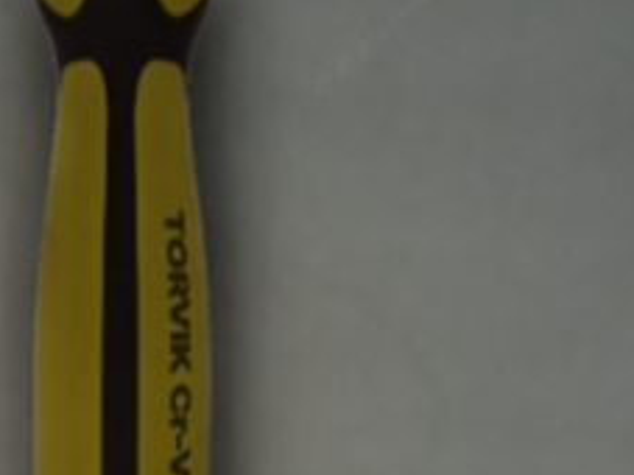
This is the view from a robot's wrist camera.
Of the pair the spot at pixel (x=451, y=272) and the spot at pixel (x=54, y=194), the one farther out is the spot at pixel (x=451, y=272).
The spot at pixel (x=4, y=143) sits 13 cm from the camera.
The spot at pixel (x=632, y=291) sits 14 cm from the camera.
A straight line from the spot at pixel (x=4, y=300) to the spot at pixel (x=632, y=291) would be 8 cm long.
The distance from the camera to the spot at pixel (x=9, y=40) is 13 cm.
